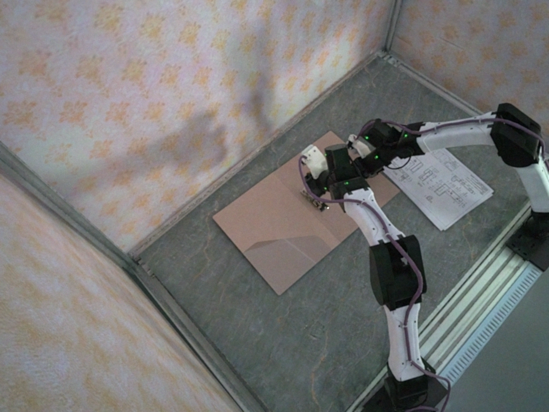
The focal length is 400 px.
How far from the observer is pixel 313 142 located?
4.391 feet

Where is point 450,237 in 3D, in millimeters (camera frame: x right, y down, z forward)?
(509, 90, 1170)

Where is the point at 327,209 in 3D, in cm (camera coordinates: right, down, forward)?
(16.0, 1.0, 122.2)

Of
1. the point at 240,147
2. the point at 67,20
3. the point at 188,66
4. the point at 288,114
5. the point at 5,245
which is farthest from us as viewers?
the point at 288,114

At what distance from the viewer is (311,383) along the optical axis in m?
1.02

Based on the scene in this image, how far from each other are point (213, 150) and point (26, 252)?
2.468 feet

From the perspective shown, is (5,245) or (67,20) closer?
(5,245)

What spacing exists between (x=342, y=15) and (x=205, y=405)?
1.10 meters

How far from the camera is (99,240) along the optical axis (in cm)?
102.9

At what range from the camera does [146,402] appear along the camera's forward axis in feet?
1.42

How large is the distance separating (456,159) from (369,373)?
27.85 inches

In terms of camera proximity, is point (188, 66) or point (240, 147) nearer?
point (188, 66)

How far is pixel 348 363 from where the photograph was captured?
103.5cm

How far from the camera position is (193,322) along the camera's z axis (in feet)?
3.80

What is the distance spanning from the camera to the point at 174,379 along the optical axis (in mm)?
640

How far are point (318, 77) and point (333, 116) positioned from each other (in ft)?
0.46

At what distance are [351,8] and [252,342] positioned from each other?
1.01m

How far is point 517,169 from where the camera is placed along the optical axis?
3.106ft

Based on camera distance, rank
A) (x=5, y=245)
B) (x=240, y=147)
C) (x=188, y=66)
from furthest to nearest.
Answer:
(x=240, y=147) > (x=188, y=66) > (x=5, y=245)

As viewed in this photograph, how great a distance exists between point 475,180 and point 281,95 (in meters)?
0.65

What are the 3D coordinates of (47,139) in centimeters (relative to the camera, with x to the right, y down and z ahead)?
(-42.9, -12.5, 76.6)

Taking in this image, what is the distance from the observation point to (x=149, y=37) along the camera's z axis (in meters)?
0.78

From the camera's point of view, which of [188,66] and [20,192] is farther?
[188,66]
